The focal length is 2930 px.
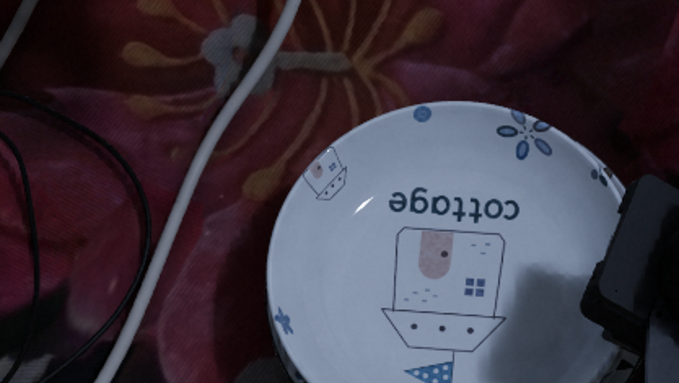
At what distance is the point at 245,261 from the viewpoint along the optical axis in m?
1.523

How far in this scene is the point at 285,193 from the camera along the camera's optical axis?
153.8 cm

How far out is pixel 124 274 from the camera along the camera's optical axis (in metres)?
1.525

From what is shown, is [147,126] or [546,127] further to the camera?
[147,126]

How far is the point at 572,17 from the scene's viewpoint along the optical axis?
5.147ft

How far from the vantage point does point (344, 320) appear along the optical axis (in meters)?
1.458

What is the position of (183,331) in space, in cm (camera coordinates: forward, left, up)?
(150.9, 8.1, -7.2)

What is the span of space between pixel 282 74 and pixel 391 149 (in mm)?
112

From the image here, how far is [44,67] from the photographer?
1580 mm

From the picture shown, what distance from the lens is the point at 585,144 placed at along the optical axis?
60.50 inches

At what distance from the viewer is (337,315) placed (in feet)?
4.786

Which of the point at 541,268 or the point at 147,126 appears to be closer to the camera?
the point at 541,268

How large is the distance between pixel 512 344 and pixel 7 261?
0.905ft

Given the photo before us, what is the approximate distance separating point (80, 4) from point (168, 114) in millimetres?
85

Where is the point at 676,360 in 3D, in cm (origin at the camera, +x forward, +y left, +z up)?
(131.6, -15.2, -7.6)
